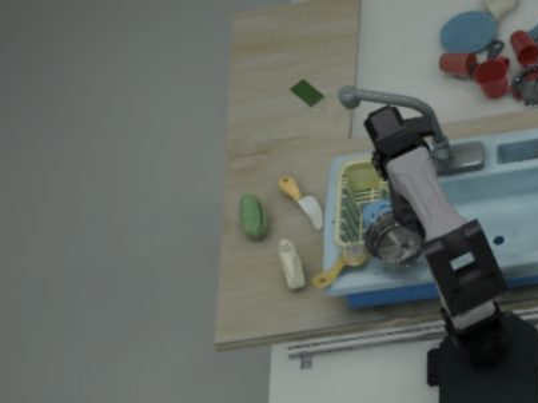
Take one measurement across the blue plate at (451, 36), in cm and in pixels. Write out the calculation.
Real size ≈ 9.8 cm
Edges: (440, 32), (496, 32)
Size in pixels = 496 - 440 = 56 px
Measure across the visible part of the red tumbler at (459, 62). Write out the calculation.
Real size ≈ 6.0 cm
Edges: (439, 57), (473, 66)
Size in pixels = √((473 - 439)² + (66 - 57)²) = 35 px
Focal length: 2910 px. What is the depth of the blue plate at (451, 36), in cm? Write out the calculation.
Distance from the camera = focal length · real size / size in pixels = 2910 · 9.8 / 56 = 509.3 cm
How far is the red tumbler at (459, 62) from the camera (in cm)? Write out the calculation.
Distance from the camera = focal length · real size / size in pixels = 2910 · 6.0 / 35 = 498.9 cm
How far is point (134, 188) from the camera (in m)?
5.950
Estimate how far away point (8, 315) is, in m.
5.812
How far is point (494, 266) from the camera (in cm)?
411.4
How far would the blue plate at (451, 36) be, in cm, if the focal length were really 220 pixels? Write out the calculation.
Distance from the camera = focal length · real size / size in pixels = 220 · 9.8 / 56 = 38.5 cm
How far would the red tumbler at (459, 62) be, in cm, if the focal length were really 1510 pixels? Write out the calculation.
Distance from the camera = focal length · real size / size in pixels = 1510 · 6.0 / 35 = 258.9 cm
